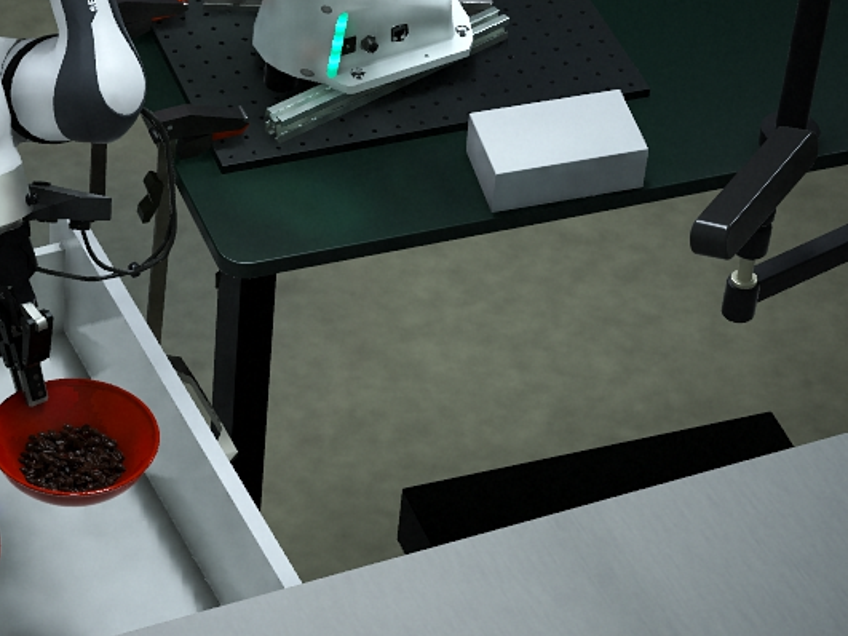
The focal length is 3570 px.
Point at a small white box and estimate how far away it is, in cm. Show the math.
Pixel: (551, 131)
Edge pixels: (471, 164), (641, 136)
Size in the image = √((641 - 471)² + (164 - 136)²) = 172 px
Real size ≈ 17.0 cm
Depth = focal length · real size / size in the image = 3570 · 17.0 / 172 = 352.8 cm
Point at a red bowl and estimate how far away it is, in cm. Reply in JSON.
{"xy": [58, 435], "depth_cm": 331.4}
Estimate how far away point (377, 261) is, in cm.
501.4
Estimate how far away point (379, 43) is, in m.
3.576
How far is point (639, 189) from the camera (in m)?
3.534
